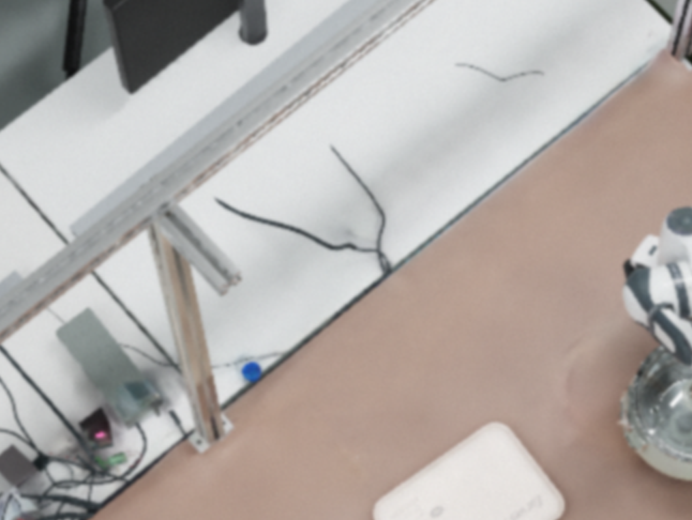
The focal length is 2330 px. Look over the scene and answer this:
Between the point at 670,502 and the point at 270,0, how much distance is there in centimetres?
128.5

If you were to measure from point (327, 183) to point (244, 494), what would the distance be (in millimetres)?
649

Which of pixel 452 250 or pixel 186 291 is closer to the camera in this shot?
pixel 186 291

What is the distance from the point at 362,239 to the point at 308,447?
43.4 centimetres

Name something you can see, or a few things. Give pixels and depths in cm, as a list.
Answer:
- light green pot (649,455): 424.3 cm
- white tray (432,517): 427.8 cm

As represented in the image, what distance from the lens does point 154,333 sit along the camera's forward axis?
4430mm

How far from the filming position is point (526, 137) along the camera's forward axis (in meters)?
4.57

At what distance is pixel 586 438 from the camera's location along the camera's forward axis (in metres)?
4.33

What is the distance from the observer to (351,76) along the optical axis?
15.173 feet

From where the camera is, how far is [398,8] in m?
3.36

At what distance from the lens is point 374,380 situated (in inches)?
172.48

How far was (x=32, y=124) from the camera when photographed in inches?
180.85

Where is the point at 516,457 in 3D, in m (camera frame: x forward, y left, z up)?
(4.319, -0.317, -0.365)

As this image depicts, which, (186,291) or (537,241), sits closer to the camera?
(186,291)

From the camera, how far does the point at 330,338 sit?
4.41 meters

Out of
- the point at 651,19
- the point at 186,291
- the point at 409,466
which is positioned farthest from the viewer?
the point at 651,19

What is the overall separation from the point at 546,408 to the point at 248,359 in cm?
56.9

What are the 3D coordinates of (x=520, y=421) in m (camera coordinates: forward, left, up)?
(4.348, -0.326, -0.301)
